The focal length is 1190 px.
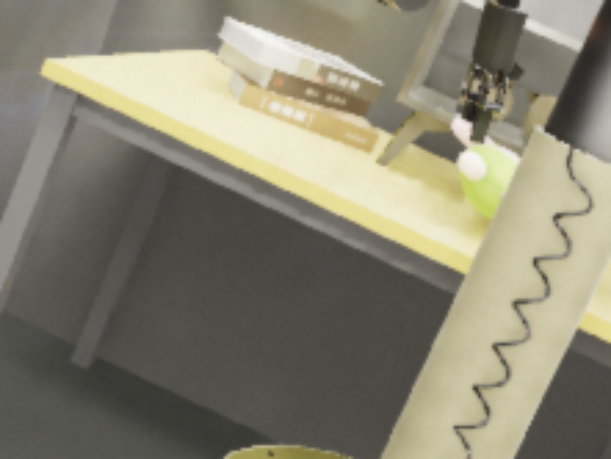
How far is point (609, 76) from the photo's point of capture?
1439 millimetres

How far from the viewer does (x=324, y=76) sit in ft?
6.94

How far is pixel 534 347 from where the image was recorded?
1507 millimetres

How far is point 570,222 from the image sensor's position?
1464 millimetres

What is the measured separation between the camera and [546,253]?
1.48 metres

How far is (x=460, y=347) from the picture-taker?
1535 mm

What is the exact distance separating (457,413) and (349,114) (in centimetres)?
82.5

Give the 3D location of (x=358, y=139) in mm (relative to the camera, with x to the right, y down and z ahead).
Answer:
(94, -162, 2137)

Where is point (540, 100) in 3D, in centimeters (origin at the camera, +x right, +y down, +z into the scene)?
(40.7, -22.3, 205.7)

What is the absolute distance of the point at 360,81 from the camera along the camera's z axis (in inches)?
84.92

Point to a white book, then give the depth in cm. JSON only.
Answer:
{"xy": [286, 51], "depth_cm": 205.8}

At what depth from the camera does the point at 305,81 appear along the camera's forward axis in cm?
212.3

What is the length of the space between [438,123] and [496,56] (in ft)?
0.89
